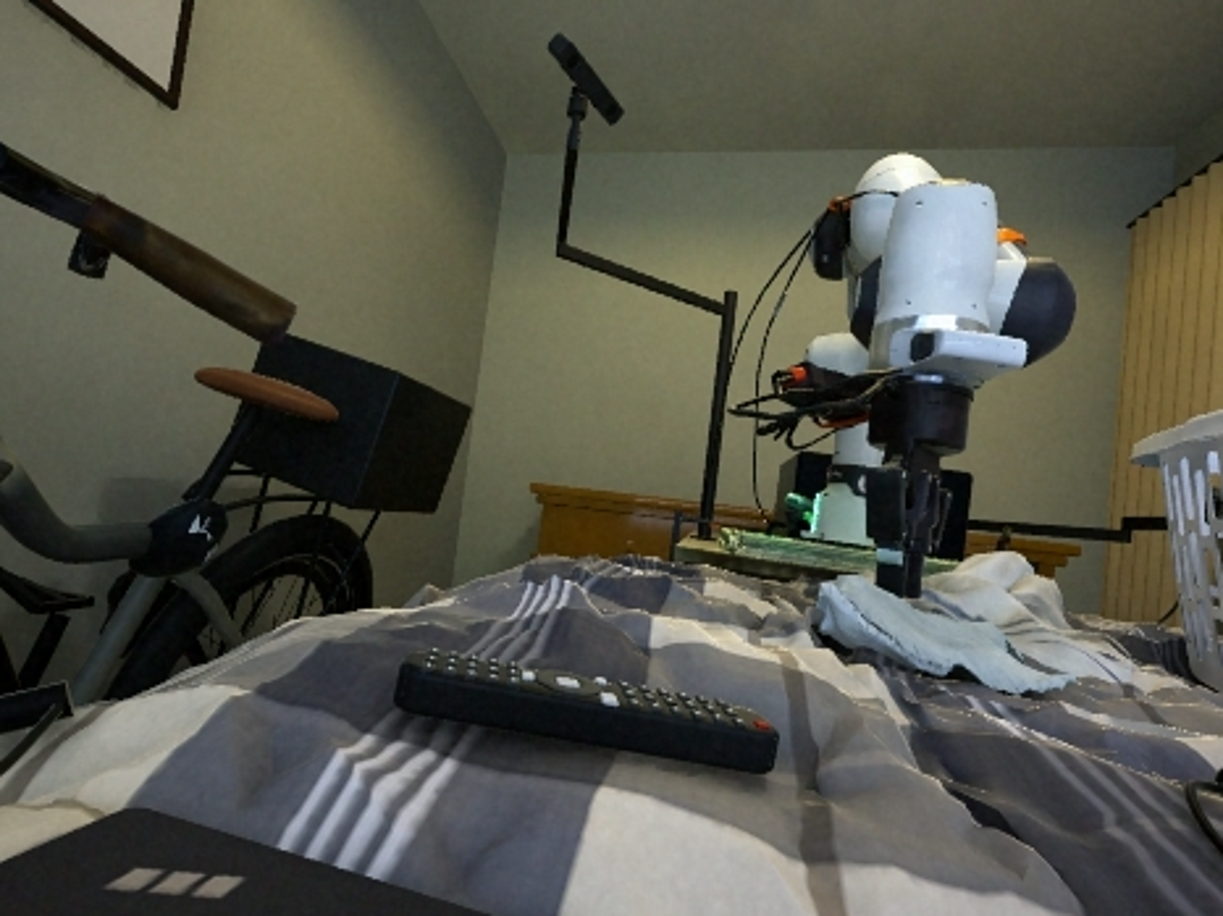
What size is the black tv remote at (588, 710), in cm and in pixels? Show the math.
True size: about 16.6 cm
Edges: (396, 677), (779, 743)
Apparent size = sqrt((779 - 396)^2 + (743 - 677)^2) = 389 px
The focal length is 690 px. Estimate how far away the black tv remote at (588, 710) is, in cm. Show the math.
Depth = focal length * true size / apparent size = 690 * 16.6 / 389 = 29.4 cm
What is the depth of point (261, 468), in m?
1.284
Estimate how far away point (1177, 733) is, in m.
0.401
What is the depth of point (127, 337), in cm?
139.5
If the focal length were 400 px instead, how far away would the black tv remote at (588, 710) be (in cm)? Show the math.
Depth = focal length * true size / apparent size = 400 * 16.6 / 389 = 17.1 cm
